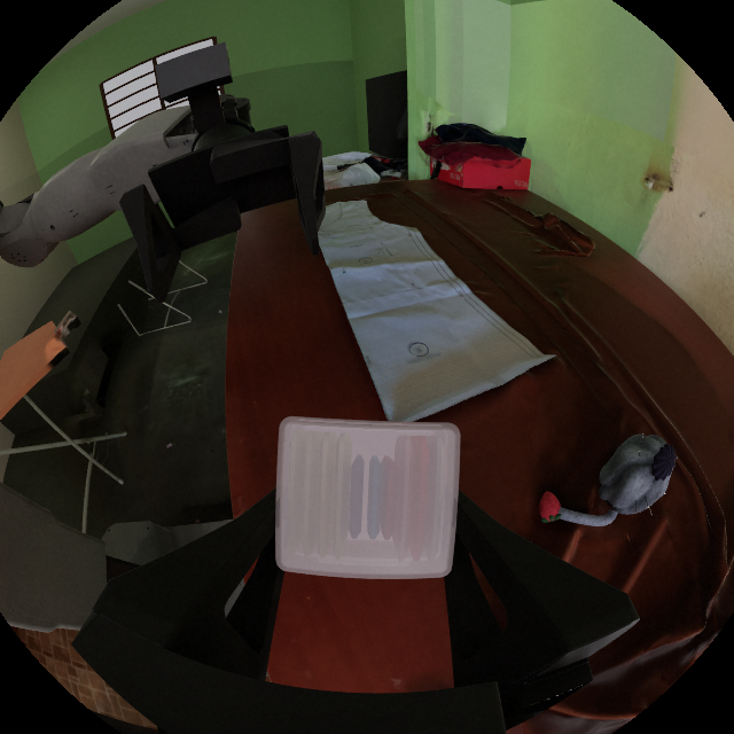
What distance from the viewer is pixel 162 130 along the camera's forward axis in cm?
17.7

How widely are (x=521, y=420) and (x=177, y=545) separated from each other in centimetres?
101.4

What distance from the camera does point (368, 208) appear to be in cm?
71.4

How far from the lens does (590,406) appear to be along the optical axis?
0.996 ft

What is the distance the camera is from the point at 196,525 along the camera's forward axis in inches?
30.22

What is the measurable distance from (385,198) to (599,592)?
887mm

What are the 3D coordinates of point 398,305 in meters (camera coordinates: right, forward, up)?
(0.046, 0.434, 0.089)

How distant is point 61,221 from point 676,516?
0.830 m

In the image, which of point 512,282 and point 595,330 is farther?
point 512,282

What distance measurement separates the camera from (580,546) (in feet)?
0.667

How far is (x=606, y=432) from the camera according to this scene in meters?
0.276

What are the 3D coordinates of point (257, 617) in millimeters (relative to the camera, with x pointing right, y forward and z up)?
(-34, 68, -78)

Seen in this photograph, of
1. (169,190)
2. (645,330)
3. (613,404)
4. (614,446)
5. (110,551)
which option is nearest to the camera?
(169,190)

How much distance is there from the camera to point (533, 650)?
31 millimetres

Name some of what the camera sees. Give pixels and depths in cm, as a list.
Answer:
- translucent plastic box (353, 476): 8.3 cm
- grey pincushion (637, 469): 18.0 cm
- maroon folded fabric (484, 148): 74.2 cm

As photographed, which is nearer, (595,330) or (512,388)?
(512,388)

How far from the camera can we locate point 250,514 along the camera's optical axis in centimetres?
7.3

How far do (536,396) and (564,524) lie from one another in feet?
0.492
